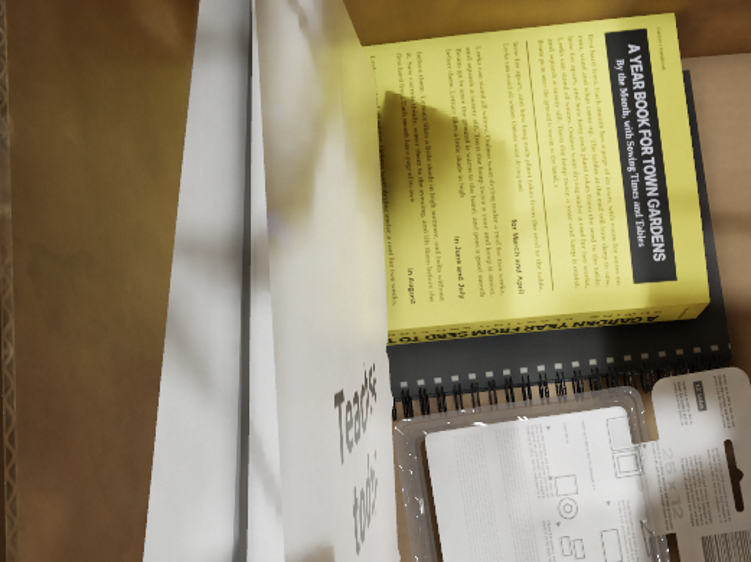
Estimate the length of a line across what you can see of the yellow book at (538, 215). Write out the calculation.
Actual span ~ 14.2 cm
Edge pixels: (522, 29), (548, 329)
Span in the image = sqrt((548 - 522)**2 + (329 - 29)**2) = 301 px
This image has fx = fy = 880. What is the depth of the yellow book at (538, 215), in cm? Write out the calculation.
Depth = focal length * actual span / span in the image = 880 * 14.2 / 301 = 41.5 cm
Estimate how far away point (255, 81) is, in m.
0.18
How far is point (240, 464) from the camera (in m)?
0.20
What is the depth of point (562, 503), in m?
0.41
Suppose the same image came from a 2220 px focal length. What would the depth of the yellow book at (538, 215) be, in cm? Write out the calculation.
Depth = focal length * actual span / span in the image = 2220 * 14.2 / 301 = 104.7 cm
